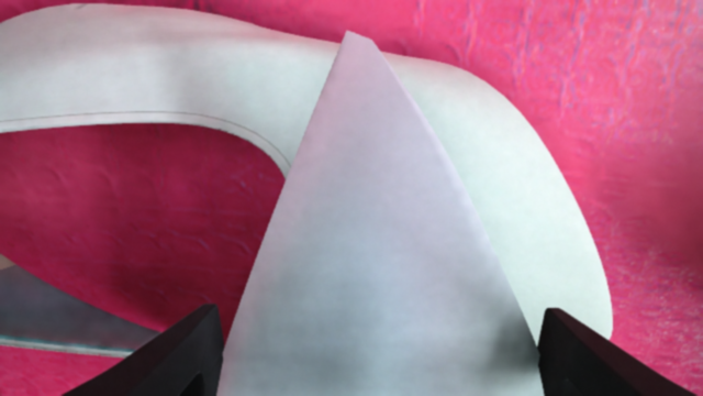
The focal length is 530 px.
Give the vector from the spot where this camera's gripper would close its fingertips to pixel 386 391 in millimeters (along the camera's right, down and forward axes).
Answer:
(2, 16, 6)

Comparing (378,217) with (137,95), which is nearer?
(378,217)

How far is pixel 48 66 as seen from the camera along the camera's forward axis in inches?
4.97

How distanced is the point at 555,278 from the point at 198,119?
107mm

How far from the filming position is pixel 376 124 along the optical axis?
90 millimetres

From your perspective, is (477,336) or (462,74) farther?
(462,74)

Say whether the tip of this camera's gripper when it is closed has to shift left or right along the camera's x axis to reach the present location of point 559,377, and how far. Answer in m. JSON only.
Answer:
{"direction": "right", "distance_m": 0.035}

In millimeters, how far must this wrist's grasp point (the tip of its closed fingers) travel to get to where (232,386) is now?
38

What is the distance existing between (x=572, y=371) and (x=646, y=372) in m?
0.02

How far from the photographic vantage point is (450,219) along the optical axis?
0.10 m

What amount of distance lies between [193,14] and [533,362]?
0.12 meters

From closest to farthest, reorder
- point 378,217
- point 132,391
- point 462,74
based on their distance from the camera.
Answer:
point 132,391 < point 378,217 < point 462,74

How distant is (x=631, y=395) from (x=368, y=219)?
0.05 metres

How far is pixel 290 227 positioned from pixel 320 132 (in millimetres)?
21

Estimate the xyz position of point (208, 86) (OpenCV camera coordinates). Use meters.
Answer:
(-0.037, -0.029, 0.135)

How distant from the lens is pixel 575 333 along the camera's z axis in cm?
9.7

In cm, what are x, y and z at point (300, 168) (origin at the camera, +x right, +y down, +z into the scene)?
(-0.9, -0.5, 9.5)

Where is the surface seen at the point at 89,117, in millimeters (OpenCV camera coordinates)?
(-62, -19, 125)

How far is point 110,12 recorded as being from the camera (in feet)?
0.47

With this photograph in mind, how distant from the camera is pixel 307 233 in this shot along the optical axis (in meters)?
0.10

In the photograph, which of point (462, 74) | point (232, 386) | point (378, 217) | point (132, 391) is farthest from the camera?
point (462, 74)

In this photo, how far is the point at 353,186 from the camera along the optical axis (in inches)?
3.80

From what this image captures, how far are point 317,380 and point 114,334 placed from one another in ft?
0.34

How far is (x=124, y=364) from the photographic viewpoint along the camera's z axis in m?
0.09

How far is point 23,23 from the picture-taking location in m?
0.14

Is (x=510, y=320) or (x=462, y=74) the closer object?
(x=510, y=320)

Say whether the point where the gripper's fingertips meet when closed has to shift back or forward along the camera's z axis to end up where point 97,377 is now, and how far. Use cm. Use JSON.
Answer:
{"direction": "back", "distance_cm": 3.7}
